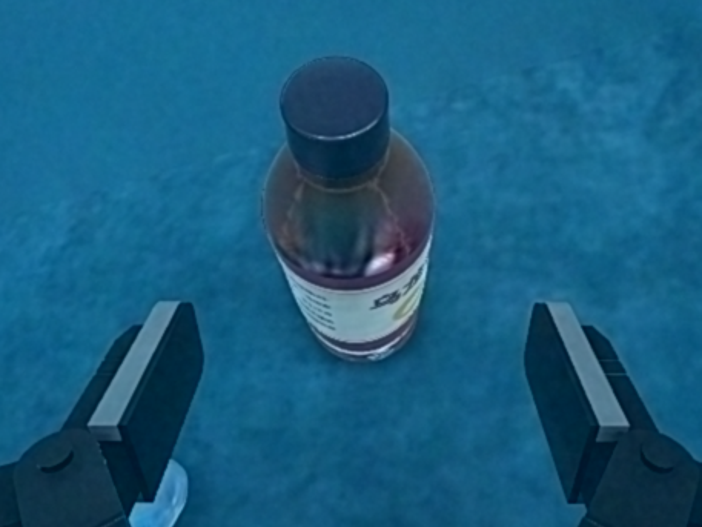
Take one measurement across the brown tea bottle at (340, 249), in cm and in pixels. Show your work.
Actual span ~ 5.5 cm
Endpoints: (278, 258), (431, 237)
Span in the image = sqrt((431 - 278)**2 + (258 - 237)**2) = 154 px
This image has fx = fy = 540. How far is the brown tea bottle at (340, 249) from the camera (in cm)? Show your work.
Distance = focal length * actual span / span in the image = 540 * 5.5 / 154 = 19.3 cm
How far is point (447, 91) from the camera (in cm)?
38.8
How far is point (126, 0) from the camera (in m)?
0.432
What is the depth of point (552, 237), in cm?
33.7
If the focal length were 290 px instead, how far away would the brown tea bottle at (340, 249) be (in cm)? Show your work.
Distance = focal length * actual span / span in the image = 290 * 5.5 / 154 = 10.4 cm
